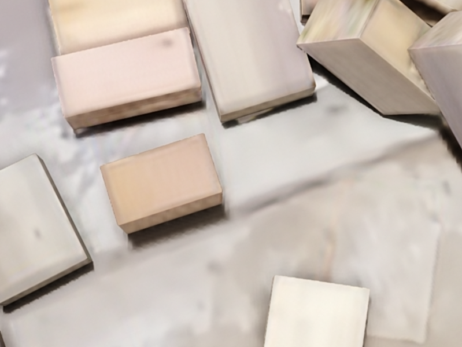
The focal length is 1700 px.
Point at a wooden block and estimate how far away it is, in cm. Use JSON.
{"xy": [169, 80], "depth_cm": 41.2}
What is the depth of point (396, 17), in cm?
40.8
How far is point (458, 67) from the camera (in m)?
0.398
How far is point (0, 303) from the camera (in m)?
0.412
